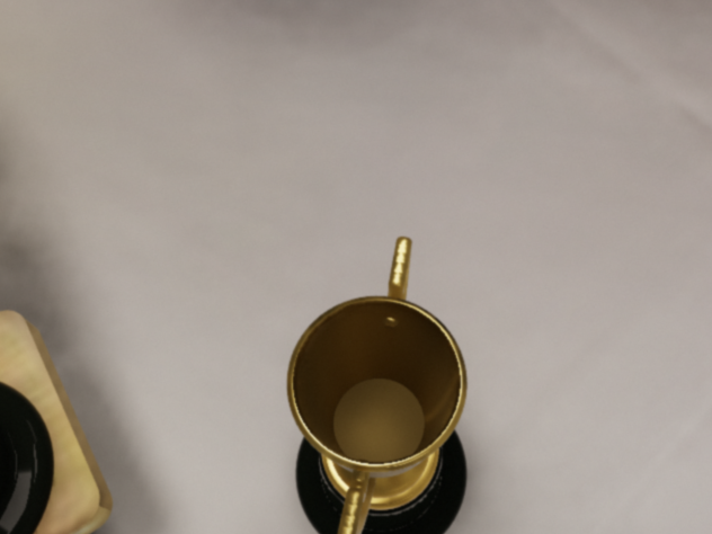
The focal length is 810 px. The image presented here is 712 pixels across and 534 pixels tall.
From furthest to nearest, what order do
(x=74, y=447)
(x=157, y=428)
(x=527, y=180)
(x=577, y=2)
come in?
(x=577, y=2)
(x=527, y=180)
(x=157, y=428)
(x=74, y=447)

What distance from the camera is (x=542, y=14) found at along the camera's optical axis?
29.2cm

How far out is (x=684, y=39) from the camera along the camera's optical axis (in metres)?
0.29

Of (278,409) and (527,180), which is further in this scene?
(527,180)

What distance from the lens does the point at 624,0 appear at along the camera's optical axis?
0.963ft

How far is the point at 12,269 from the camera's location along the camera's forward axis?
0.851 ft

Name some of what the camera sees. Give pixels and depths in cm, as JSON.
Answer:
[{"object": "gold trophy", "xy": [389, 392], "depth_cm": 18.0}]

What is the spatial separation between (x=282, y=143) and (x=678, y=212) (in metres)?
0.13

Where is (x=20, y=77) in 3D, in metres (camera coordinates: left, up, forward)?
(0.119, 0.067, 0.289)

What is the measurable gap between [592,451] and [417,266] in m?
0.07

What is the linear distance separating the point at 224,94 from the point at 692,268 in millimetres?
165

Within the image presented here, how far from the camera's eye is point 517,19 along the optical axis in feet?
0.96

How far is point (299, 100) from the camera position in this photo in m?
0.28

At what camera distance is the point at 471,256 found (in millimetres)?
255

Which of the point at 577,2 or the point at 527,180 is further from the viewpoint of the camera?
the point at 577,2

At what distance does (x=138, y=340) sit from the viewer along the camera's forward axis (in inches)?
9.78

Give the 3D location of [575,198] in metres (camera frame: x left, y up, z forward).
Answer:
(-0.071, 0.022, 0.262)

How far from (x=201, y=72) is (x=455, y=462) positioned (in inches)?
6.31
